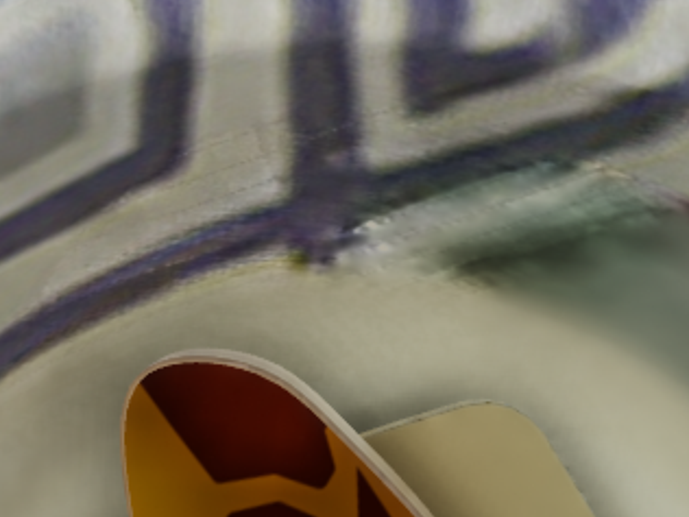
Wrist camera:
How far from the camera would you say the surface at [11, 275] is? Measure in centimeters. 15.3 centimeters
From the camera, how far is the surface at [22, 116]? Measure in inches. 5.4 inches
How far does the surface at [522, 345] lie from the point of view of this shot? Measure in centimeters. 16.9 centimeters
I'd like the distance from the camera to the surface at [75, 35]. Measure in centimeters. 13.5 centimeters
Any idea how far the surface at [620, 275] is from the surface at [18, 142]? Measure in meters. 0.051 meters
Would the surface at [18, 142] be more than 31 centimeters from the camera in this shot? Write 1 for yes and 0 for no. 0
